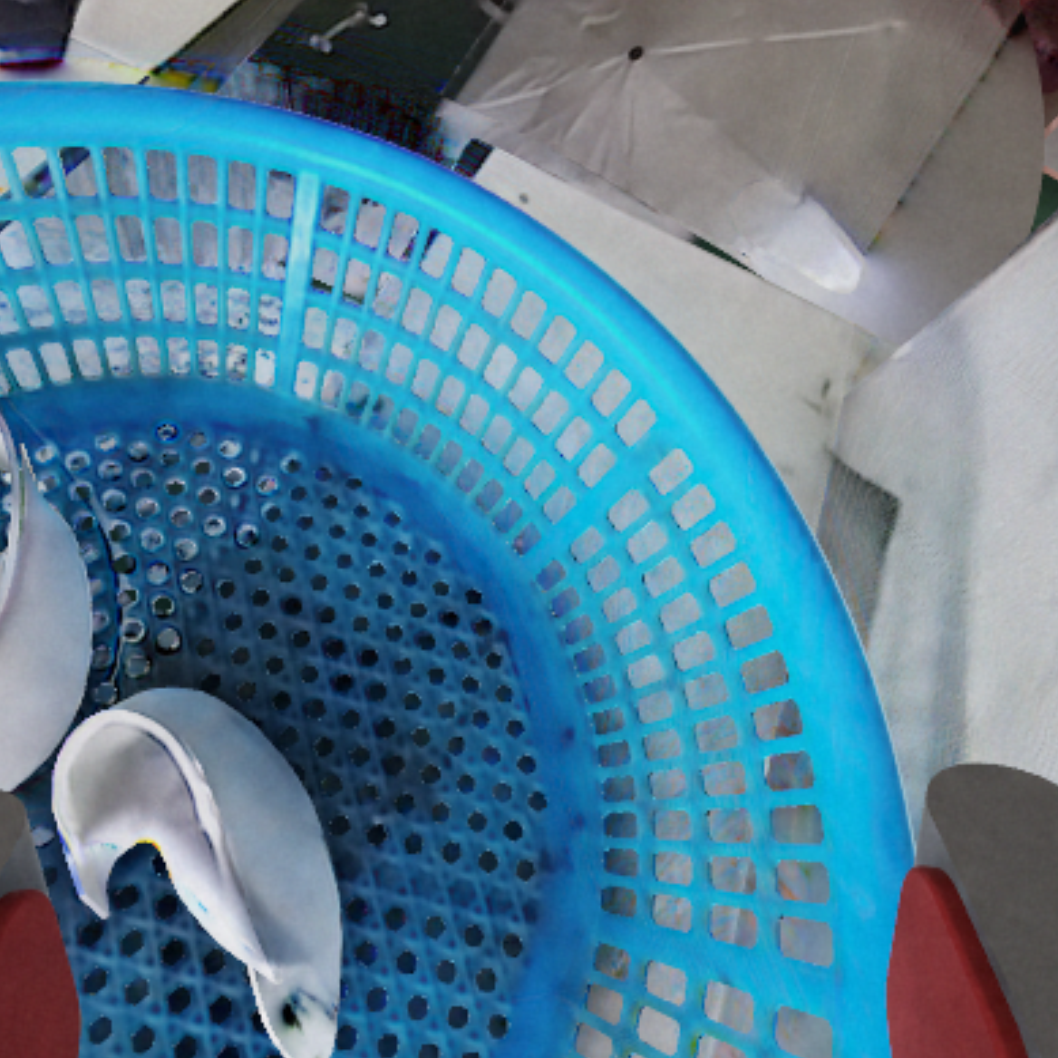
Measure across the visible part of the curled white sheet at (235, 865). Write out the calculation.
Actual size ≈ 13.0 cm
Edges: (70, 737), (342, 948)
Size in pixels = √((342 − 70)² + (948 − 737)²) = 344 px
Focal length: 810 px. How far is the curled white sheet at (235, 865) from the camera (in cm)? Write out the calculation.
Depth = focal length × actual size / size in pixels = 810 × 13.0 / 344 = 30.6 cm
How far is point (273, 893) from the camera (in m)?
0.29
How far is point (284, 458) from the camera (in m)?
0.41
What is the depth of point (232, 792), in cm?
30.4
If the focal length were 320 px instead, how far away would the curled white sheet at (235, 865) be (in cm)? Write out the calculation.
Depth = focal length × actual size / size in pixels = 320 × 13.0 / 344 = 12.1 cm
